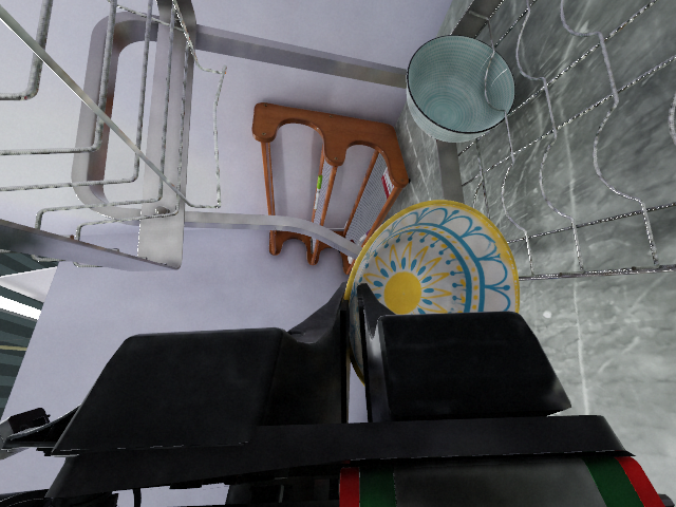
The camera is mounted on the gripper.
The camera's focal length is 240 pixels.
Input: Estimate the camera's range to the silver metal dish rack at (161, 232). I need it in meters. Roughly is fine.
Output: Depth: 0.21 m.
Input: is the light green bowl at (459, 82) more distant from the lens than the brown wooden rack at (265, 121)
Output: no
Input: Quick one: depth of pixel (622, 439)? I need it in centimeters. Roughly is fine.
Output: Looks like 17 cm.
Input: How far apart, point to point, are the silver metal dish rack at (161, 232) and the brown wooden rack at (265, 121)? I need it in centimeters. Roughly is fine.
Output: Approximately 36 cm.
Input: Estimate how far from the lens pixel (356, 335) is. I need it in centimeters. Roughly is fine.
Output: Roughly 13 cm from the viewpoint.
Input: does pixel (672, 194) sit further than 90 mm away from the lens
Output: yes
